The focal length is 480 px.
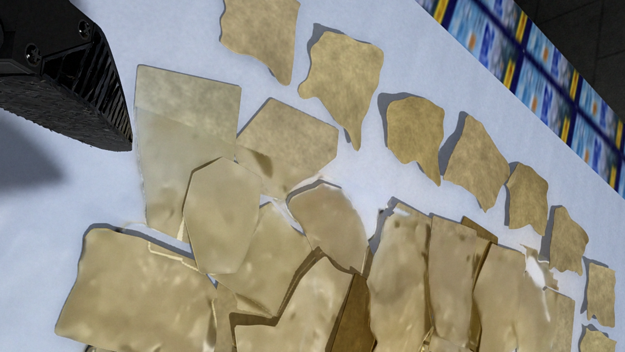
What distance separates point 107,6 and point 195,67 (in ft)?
0.23

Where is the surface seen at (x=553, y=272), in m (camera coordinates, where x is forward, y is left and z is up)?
(0.568, -0.283, -0.113)

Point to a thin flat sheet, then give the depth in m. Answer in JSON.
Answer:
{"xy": [210, 226], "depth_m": 0.336}

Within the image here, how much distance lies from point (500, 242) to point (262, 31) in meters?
0.33

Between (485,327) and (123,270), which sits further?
(485,327)

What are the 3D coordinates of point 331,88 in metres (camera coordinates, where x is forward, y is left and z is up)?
(0.418, -0.017, 0.076)

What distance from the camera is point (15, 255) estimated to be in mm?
279

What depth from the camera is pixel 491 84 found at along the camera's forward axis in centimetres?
54.8

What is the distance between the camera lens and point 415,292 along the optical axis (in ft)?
1.43

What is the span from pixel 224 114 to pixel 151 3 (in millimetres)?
92

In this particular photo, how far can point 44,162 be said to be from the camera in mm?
294

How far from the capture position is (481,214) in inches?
20.05

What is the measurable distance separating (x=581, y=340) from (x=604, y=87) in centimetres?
112.6

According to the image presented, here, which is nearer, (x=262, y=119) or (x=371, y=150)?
(x=262, y=119)

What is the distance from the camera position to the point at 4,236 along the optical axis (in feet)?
0.91

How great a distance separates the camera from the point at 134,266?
30.8 cm

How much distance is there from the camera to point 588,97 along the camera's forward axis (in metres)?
0.67

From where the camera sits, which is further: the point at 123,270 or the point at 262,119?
the point at 262,119
